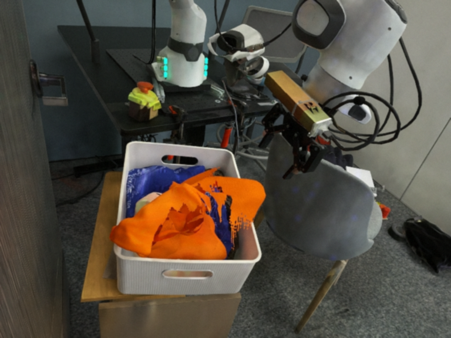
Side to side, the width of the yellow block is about eighty-seven millimetres.
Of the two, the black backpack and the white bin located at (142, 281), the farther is the black backpack.
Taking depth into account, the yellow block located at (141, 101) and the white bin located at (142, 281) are five hundred fifteen millimetres apart.
